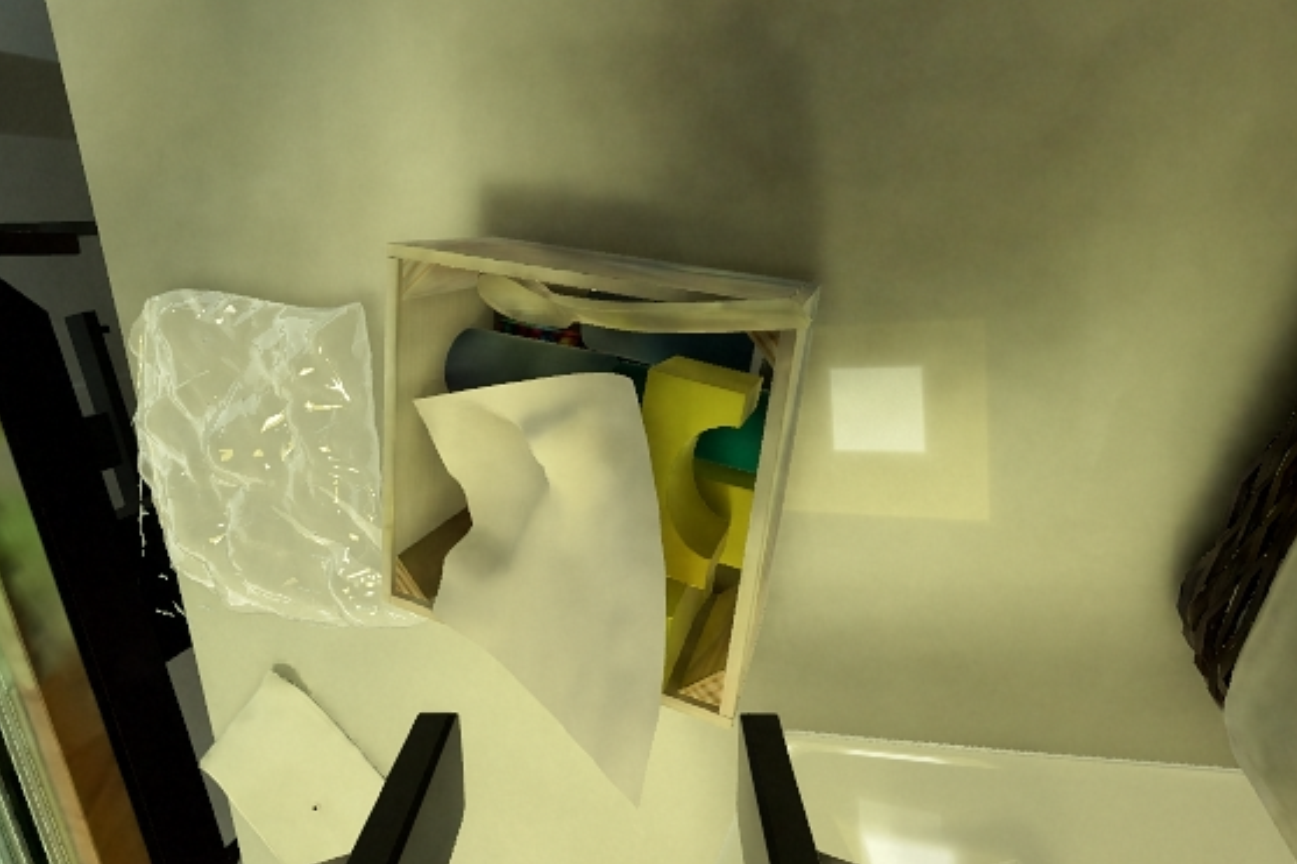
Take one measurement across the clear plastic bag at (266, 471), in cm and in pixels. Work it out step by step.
Physical span ≈ 16.0 cm
Edge pixels: (229, 293), (297, 621)
Span in the image = √((297 − 229)² + (621 − 293)²) = 335 px
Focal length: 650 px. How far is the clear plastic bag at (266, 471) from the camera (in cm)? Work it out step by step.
Depth = focal length × physical span / span in the image = 650 × 16.0 / 335 = 31.0 cm
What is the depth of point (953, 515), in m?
0.22
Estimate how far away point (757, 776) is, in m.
0.10
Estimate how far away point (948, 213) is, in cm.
20.7
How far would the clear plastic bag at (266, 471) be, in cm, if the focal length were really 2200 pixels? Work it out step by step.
Depth = focal length × physical span / span in the image = 2200 × 16.0 / 335 = 105.1 cm
